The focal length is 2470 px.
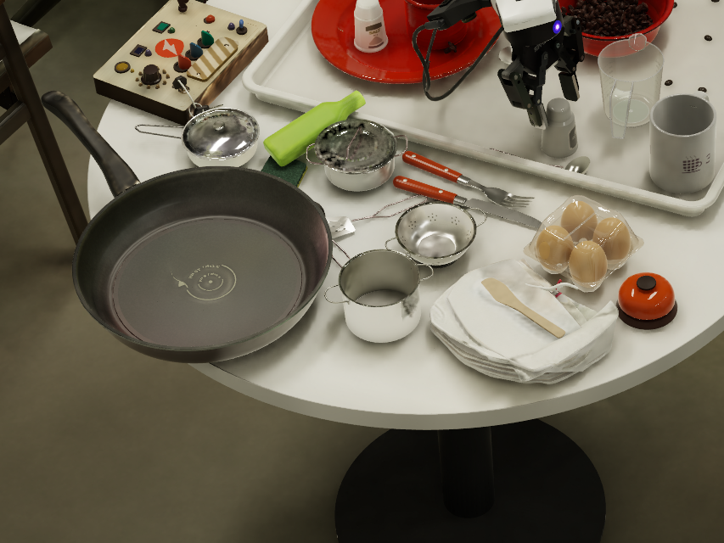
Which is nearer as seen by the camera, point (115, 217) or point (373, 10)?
point (115, 217)

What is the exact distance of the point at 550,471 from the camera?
12.022 feet

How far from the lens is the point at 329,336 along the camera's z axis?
2.915m

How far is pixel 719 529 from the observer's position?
358.6cm

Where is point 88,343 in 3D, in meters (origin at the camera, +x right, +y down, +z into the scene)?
(-0.438, 0.115, 3.953)

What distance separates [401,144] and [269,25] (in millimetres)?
311

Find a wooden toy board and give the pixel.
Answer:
(181, 68)

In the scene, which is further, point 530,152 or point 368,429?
point 368,429

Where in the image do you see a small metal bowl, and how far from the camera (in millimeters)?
[433,223], 3015 millimeters

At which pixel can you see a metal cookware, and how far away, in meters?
[358, 149], 3.083 meters

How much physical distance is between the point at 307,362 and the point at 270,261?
17.3 centimetres

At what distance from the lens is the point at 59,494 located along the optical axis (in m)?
3.731

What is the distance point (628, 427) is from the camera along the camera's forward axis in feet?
12.265

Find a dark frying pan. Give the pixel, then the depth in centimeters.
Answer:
(174, 286), 298.6 centimeters

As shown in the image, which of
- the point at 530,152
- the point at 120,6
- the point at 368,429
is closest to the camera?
the point at 530,152

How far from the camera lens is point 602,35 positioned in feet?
10.568

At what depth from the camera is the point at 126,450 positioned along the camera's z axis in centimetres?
378.3

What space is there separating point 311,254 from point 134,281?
0.712 ft

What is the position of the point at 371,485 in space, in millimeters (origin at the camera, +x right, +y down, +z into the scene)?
(14, 319, 3675)

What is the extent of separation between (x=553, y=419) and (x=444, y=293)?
0.885 meters

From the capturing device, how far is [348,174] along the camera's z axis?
3056mm

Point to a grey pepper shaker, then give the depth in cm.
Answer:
(557, 148), 308.4 cm
